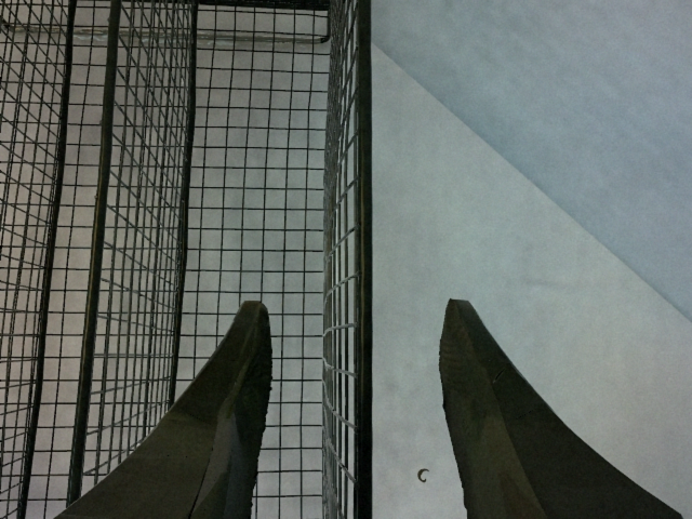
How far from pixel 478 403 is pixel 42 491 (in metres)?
0.34

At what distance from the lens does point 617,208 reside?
1.170 ft

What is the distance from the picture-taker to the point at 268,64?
407 mm

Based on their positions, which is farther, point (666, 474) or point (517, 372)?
point (666, 474)

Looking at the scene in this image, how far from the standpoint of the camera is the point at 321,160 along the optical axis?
1.306 feet

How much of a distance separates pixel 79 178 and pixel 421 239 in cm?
23.5

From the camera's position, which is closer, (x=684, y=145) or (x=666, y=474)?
(x=684, y=145)

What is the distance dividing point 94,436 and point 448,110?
32.2 centimetres

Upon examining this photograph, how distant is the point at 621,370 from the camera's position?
1.274 ft

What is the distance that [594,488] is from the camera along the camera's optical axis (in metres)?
0.09

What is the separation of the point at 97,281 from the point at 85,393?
0.114ft

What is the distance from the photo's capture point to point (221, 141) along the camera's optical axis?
395 mm

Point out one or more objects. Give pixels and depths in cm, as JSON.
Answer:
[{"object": "black wire rack", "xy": [360, 494], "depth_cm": 13.6}]

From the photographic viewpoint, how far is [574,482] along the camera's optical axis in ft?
0.29

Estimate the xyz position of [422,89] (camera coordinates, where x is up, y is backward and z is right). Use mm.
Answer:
(123, -412, 55)

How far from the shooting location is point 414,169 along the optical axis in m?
0.40

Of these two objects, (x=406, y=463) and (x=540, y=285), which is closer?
(x=406, y=463)

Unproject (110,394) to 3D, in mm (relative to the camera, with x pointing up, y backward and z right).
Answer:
(-86, -364, -150)
